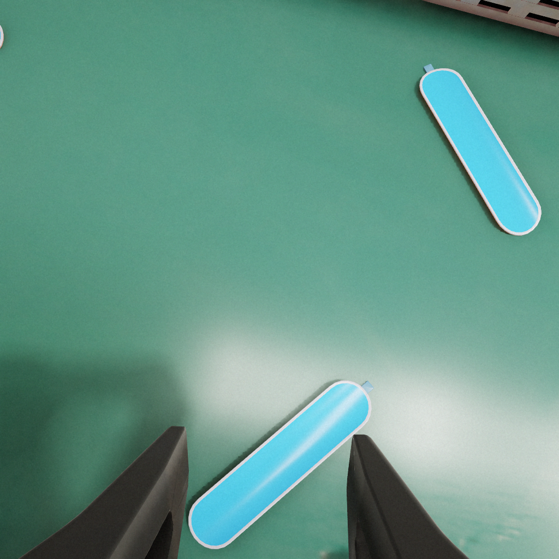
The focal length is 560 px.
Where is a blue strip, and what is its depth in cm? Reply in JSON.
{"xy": [493, 189], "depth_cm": 17.5}
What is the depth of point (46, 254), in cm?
17.5
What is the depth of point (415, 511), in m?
0.077
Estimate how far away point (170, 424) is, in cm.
16.2
